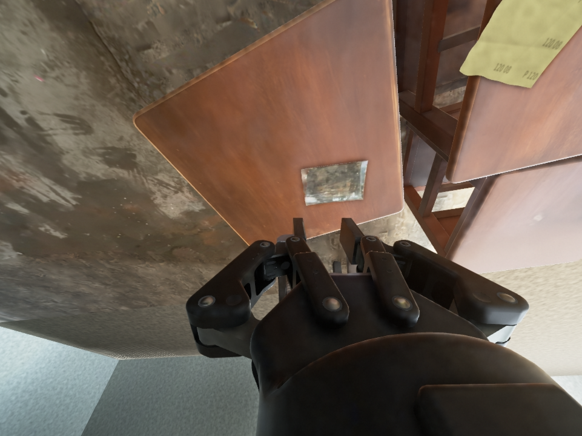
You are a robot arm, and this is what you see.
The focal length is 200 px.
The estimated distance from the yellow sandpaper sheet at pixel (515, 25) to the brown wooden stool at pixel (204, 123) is 44.0 cm.
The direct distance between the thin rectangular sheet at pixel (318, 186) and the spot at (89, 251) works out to 174.8 cm.
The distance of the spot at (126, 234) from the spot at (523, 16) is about 168.9 cm.
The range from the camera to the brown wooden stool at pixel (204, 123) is 33.9 cm.
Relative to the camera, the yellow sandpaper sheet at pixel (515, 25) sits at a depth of 25.7 cm.
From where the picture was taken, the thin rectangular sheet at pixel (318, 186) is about 42.8 cm away.
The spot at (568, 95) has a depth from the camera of 31.2 cm.
